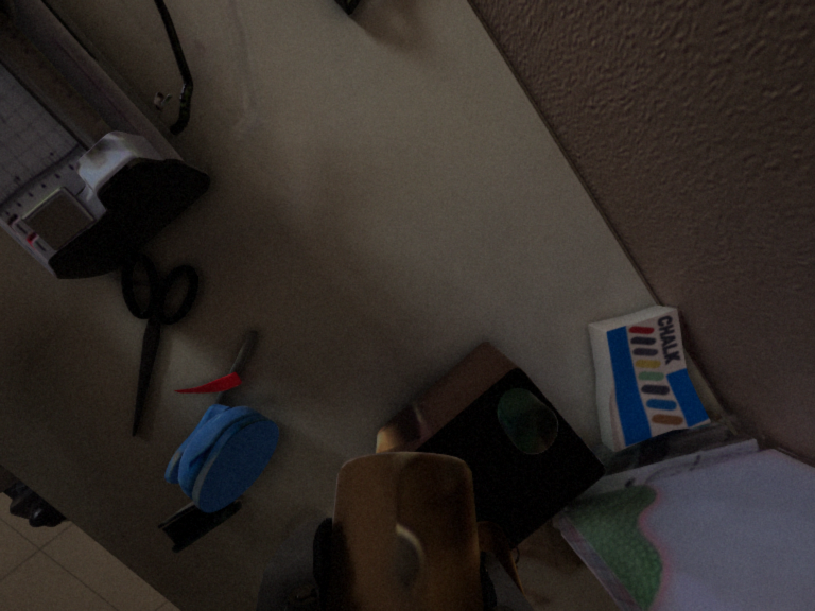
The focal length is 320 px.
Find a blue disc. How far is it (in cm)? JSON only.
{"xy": [223, 450], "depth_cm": 25.3}
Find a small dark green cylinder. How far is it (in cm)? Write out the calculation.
Position in the image: (529, 435)
Opposite edges: (509, 438), (543, 404)
Size in pixels = √((543 - 509)² + (438 - 404)²) = 48 px
Physical size ≈ 3.2 cm
Depth = focal length × physical size / size in pixels = 320 × 3.2 / 48 = 21.3 cm
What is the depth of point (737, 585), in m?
0.20
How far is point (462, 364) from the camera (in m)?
0.31
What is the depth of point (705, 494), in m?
0.27
